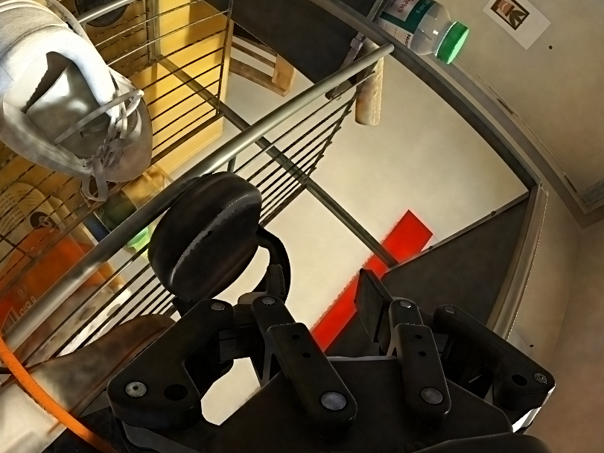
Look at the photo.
Question: How far must the end effector move forward until its tips are level with the shoe rack at <444, 275>?
1: 211 millimeters
2: 128 millimeters
Answer: 2

Question: Which is nearer the gripper, the spot at pixel <491, 307> or the shoe at <68, 111>?
1: the shoe at <68, 111>
2: the spot at pixel <491, 307>
Answer: 2

Question: The spot at pixel <77, 112>: lateral and vertical shift needed to align the TCP?
1: 184 millimeters to the right; 103 millimeters up
2: 184 millimeters to the left; 103 millimeters up
3: 184 millimeters to the right; 103 millimeters down
4: 184 millimeters to the left; 103 millimeters down
Answer: 2

Question: would 40 millimeters of forward travel leave the gripper short of the spot at pixel <77, 112>
1: Yes
2: No
Answer: 1

